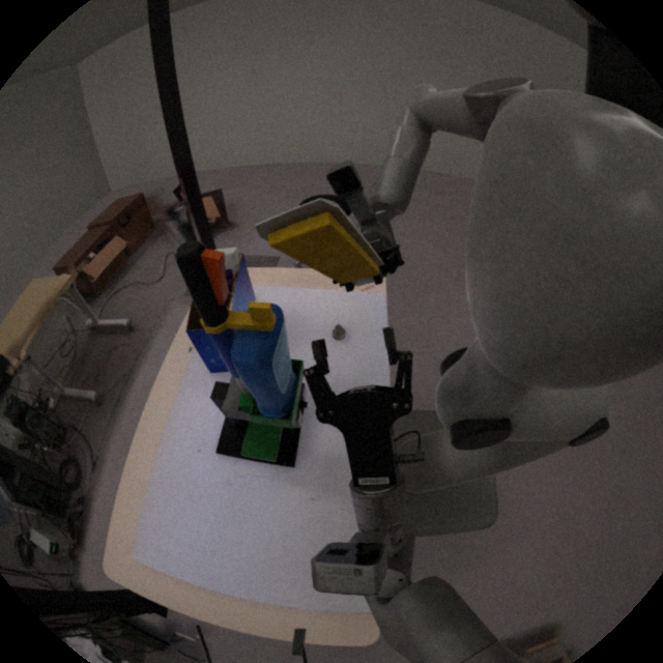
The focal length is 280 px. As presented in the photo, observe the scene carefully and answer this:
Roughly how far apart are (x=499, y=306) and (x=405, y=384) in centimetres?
10.5

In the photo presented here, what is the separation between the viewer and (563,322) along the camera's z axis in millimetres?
138

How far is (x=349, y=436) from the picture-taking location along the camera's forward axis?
0.820 ft

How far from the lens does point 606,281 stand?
0.100 meters

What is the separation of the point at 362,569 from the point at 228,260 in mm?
643

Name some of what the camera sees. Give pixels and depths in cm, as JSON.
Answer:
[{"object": "blue plastic bottle", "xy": [272, 366], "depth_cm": 28.7}]

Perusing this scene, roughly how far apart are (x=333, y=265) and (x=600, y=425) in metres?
0.627

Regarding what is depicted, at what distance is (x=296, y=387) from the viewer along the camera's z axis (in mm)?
395

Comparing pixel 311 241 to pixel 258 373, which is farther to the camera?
pixel 258 373

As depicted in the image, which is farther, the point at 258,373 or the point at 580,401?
the point at 580,401

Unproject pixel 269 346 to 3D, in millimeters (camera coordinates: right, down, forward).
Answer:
(-61, 15, 277)

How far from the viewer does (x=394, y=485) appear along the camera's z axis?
0.777ft

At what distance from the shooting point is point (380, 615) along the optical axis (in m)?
0.188

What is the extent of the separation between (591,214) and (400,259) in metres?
0.251

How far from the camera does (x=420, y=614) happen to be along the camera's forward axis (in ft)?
0.511

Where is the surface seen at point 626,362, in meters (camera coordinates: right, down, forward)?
(0.193, 0.020, 0.111)

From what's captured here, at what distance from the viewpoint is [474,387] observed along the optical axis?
1.106ft
